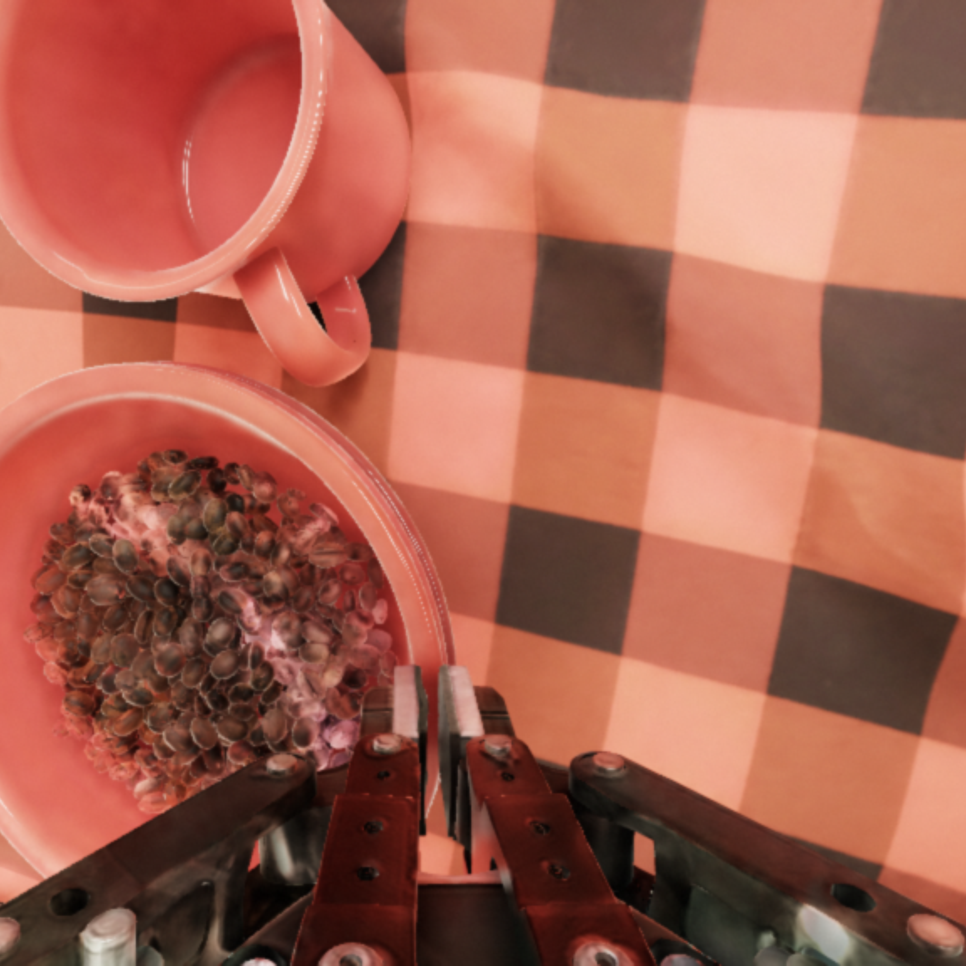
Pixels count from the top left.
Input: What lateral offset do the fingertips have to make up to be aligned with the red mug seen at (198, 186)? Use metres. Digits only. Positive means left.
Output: +0.07
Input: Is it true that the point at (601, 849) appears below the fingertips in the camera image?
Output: yes
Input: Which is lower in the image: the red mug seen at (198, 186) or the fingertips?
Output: the fingertips
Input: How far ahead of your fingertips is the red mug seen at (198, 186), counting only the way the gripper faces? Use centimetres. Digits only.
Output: 9
